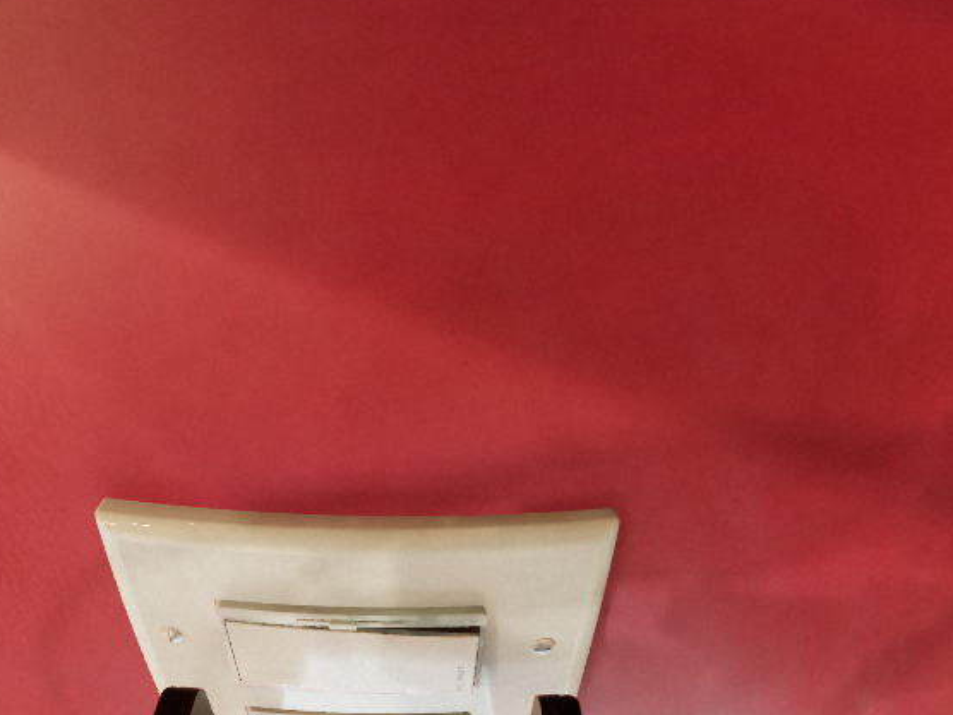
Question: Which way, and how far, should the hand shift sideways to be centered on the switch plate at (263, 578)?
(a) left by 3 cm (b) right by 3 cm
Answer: (a) left by 3 cm

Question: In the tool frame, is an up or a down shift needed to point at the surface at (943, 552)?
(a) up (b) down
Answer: (b) down

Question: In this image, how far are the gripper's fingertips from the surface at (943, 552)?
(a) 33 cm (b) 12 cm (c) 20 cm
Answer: (c) 20 cm

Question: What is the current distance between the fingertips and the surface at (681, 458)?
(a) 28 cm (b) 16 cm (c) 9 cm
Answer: (c) 9 cm

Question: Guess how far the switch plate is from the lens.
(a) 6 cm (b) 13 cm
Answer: (b) 13 cm

